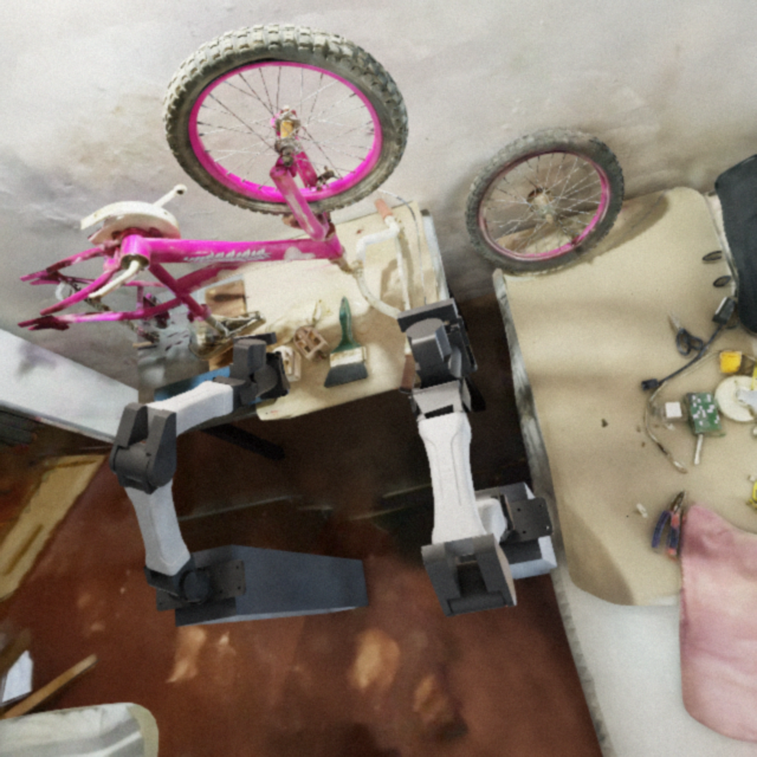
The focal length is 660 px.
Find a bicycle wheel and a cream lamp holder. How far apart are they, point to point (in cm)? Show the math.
Bicycle wheel: at (521, 154), depth ≈ 152.4 cm
Cream lamp holder: at (743, 414), depth ≈ 153.5 cm
Difference in the image plane ≈ 79.0 cm
Depth difference = 153.5 − 152.4 = 1.1 cm
Distance = √(difference in the image plane² + depth difference²) = √(79.0² + 1.1²) = 79.0 cm
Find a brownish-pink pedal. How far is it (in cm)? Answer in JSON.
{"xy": [303, 338], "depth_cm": 159.2}
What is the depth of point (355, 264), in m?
1.459
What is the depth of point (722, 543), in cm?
145.6
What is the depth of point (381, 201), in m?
1.643
